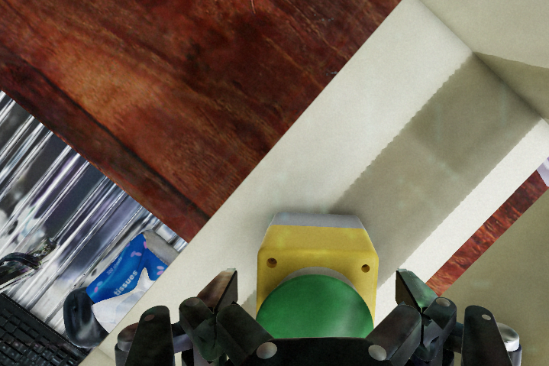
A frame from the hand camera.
Tell me which way, left or right, the TCP should go for the spot at pixel (x=368, y=218). right
to reach the spot at pixel (x=380, y=127) do the jaws go right? yes
side-to-side offset of the spot at pixel (x=145, y=254) from fingertips
(in mm) 283 left
What is the vertical displacement of the spot at pixel (x=380, y=127) from the gripper axis in the gripper's own frame (mm)? 90 up
